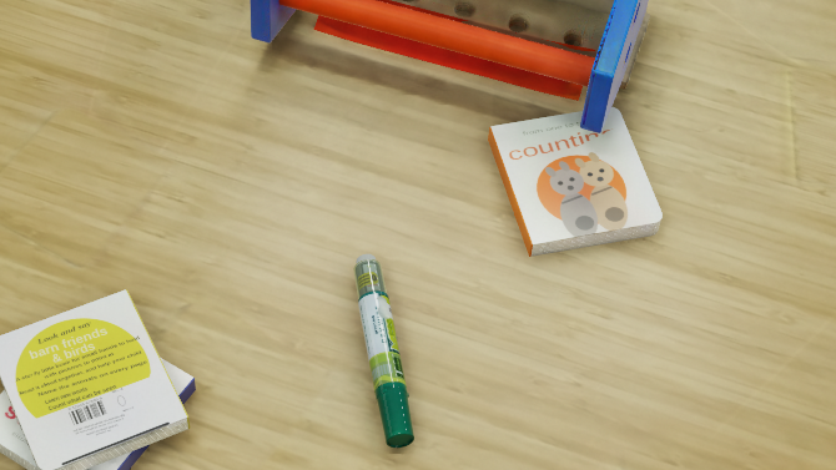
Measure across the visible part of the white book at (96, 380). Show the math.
True size ≈ 9.0 cm
Edge pixels: (15, 413), (159, 356)
Size in the image = √((159 - 15)² + (413 - 356)²) = 155 px
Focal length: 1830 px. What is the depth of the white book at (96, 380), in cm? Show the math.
Depth = focal length · true size / size in the image = 1830 · 9.0 / 155 = 106.3 cm
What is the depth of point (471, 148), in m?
1.223
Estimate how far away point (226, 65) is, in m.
1.263
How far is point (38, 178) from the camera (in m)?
1.198
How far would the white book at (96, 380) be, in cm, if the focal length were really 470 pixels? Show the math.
Depth = focal length · true size / size in the image = 470 · 9.0 / 155 = 27.3 cm
